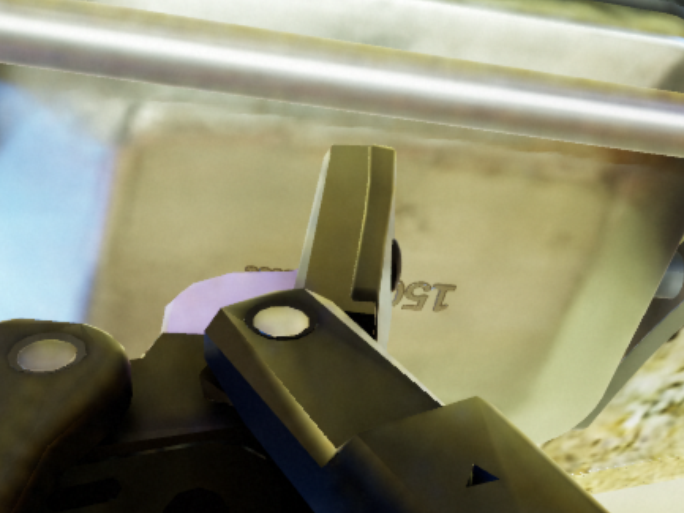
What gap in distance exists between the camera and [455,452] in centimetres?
9.4

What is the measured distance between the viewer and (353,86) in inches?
16.93

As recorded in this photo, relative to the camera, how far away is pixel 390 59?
43.4 cm

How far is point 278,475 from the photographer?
0.386 feet

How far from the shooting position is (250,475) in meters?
0.116

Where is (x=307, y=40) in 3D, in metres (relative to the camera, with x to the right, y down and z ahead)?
(-0.010, -0.063, 0.429)

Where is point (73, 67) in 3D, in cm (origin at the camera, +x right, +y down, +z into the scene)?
(-7.4, -5.2, 41.4)

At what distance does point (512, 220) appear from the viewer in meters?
0.541

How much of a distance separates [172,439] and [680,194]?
474 mm

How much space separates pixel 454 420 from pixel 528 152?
0.435m

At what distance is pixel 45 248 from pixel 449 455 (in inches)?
17.63

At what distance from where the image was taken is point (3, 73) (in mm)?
492

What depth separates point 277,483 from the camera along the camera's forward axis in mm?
117

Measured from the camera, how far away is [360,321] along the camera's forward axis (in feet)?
0.409

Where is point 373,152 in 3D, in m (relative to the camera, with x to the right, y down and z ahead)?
(0.003, -0.011, 0.153)

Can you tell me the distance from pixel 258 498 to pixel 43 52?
31.1cm
